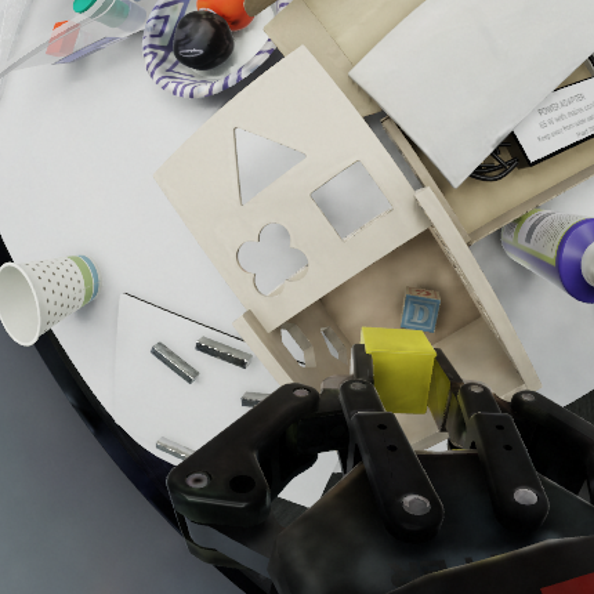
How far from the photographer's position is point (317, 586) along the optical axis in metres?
0.052

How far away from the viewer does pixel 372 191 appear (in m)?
0.328

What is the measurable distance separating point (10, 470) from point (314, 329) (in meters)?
1.527

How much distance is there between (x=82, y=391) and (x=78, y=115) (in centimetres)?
157.8

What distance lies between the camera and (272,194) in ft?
0.724

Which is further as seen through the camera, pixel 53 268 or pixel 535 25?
pixel 53 268

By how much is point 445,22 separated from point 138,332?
0.432 meters

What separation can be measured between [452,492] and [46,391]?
6.005 ft

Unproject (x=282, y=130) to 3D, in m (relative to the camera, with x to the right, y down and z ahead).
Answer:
(-0.011, -0.097, 0.209)

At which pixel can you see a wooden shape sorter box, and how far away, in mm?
(350, 303), 353 mm

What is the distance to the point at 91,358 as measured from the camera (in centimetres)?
47.1

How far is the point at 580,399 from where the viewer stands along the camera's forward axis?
3.391ft

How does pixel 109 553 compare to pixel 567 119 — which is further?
pixel 109 553

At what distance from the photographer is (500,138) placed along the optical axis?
0.813 ft

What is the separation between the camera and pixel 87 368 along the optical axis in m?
0.478

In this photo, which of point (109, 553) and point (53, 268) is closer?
point (53, 268)

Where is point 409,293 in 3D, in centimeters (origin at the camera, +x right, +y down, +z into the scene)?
(9.4, -0.4, 31.1)

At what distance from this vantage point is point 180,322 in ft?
1.343
